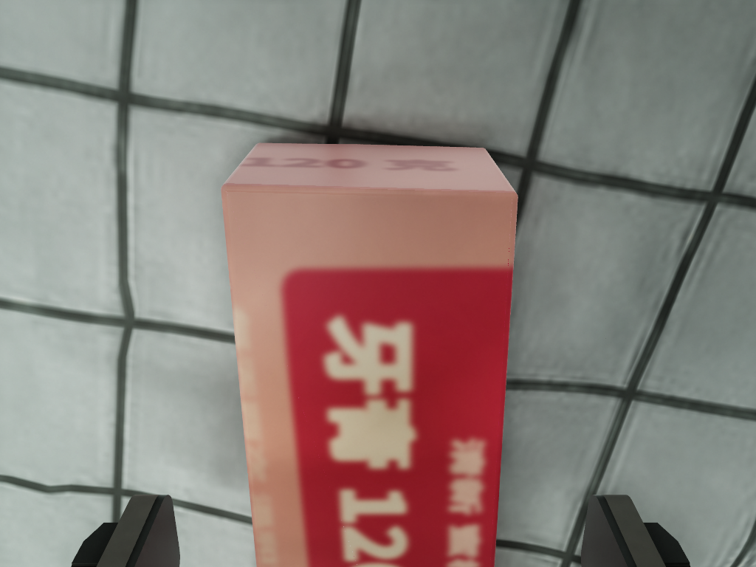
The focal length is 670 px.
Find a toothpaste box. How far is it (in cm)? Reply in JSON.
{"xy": [366, 304], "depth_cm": 10.7}
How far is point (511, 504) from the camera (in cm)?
16.7
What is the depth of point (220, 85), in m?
0.124
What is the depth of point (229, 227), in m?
0.102
